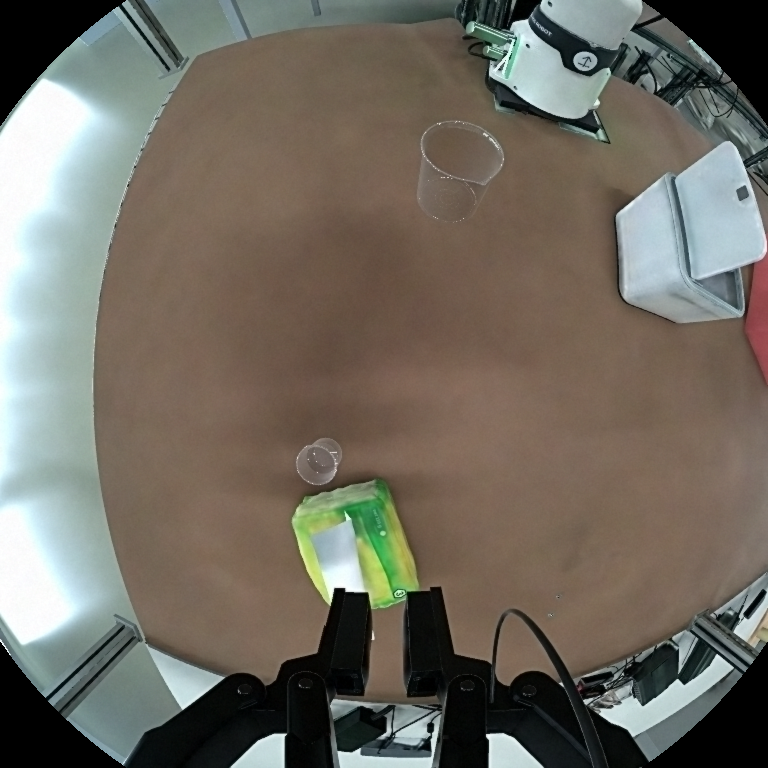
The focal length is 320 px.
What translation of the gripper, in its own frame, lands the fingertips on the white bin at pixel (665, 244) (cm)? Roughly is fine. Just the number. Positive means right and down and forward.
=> +30, -24, +11
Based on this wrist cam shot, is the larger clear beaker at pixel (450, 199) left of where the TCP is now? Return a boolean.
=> False
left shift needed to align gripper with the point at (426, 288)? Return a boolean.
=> False
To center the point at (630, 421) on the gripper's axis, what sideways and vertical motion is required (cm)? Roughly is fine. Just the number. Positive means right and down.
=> +31, -4
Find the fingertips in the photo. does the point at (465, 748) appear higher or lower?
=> Lower
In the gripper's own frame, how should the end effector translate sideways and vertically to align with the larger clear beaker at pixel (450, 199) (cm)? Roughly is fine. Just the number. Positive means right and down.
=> +6, -27
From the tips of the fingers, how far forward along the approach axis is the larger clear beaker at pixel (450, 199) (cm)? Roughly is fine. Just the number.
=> 16
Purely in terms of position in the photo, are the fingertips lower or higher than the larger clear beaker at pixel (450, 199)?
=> Lower
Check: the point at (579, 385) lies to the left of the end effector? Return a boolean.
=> False
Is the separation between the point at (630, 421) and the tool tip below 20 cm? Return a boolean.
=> False
